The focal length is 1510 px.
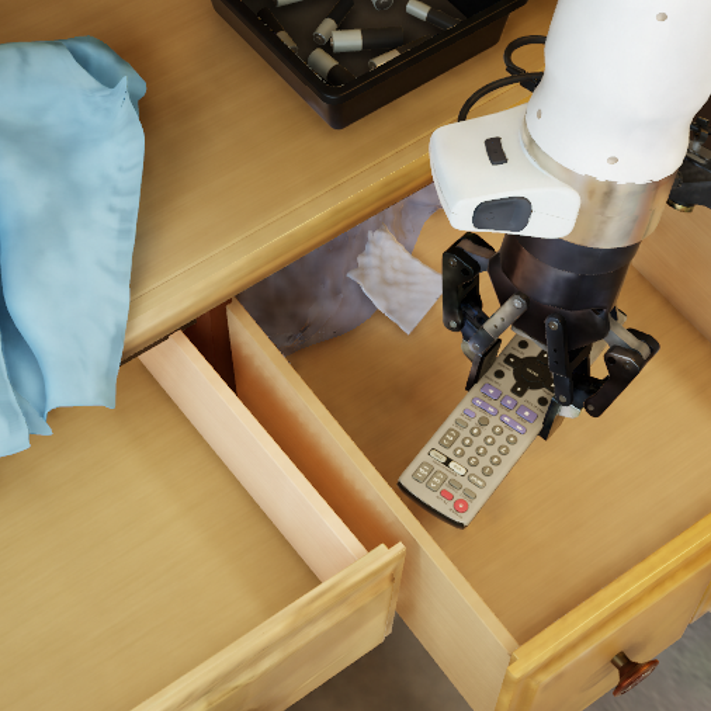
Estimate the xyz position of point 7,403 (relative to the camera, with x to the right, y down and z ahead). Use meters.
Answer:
(-0.198, 0.028, 0.866)

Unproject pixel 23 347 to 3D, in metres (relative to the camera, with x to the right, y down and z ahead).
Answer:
(-0.195, -0.004, 0.893)

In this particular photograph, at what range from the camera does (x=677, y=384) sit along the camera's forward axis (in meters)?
1.105

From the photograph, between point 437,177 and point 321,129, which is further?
point 321,129

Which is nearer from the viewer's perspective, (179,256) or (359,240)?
(179,256)

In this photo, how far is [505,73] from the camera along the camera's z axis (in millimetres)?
1033

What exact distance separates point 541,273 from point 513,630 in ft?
0.897

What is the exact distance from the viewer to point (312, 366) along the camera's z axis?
3.635ft

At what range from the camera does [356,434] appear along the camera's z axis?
42.30 inches

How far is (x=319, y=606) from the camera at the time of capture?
850mm

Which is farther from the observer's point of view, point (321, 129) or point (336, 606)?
point (321, 129)

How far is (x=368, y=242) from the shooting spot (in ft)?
3.746

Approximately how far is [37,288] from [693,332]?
50.5 cm

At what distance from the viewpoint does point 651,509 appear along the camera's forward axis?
3.425 feet

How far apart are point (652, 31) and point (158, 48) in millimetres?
435

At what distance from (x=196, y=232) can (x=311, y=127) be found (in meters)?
0.115

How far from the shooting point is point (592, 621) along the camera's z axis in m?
0.846
